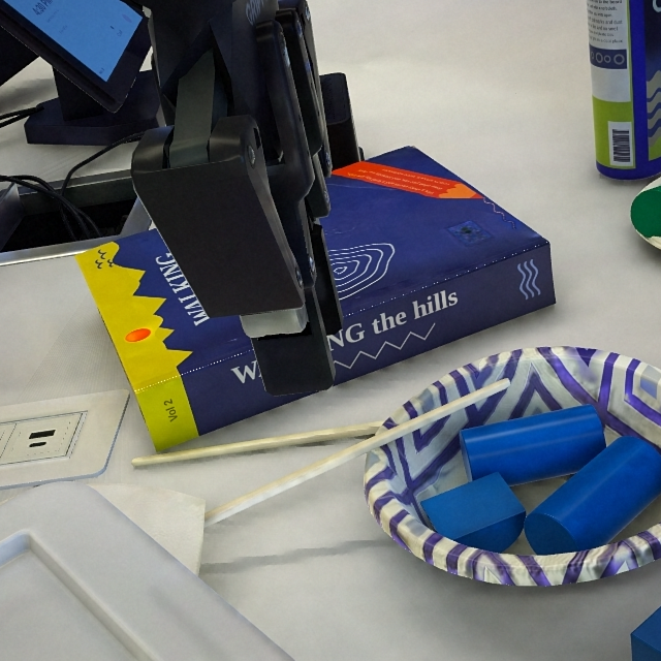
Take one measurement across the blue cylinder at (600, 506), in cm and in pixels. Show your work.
Real size ≈ 2.9 cm
Endpoints: (573, 475), (620, 530)
Apparent size = √((620 - 573)² + (530 - 475)²) = 72 px
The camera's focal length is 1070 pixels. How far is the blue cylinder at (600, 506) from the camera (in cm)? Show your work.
Distance = focal length · real size / apparent size = 1070 · 2.9 / 72 = 43.1 cm
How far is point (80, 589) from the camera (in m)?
0.29
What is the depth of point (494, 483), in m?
0.46
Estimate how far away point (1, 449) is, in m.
0.58
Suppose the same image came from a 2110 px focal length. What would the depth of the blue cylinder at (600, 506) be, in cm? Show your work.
Distance = focal length · real size / apparent size = 2110 · 2.9 / 72 = 85.0 cm
